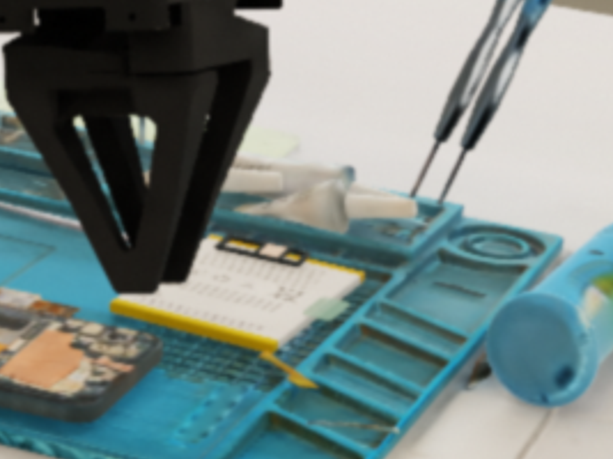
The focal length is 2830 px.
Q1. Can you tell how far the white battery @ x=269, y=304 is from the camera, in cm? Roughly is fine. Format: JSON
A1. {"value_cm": 106}

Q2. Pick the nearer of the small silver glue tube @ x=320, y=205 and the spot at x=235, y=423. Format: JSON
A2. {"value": "spot at x=235, y=423"}

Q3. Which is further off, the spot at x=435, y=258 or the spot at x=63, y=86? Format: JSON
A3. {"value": "spot at x=435, y=258"}

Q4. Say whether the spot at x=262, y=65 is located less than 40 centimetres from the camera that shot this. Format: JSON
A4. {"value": false}

